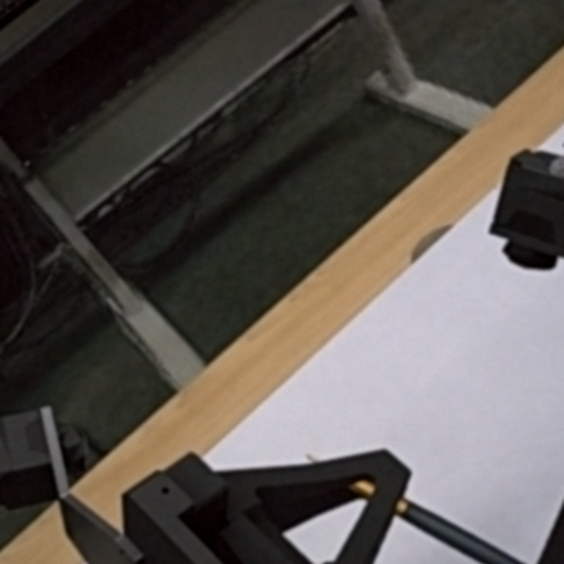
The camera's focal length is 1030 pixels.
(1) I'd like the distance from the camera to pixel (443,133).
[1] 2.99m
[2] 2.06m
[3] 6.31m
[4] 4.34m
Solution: [2]
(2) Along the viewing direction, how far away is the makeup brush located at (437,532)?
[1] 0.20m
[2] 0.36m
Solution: [2]
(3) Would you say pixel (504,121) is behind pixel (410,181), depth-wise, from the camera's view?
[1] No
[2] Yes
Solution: [1]
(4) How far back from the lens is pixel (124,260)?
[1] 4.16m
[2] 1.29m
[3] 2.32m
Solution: [3]
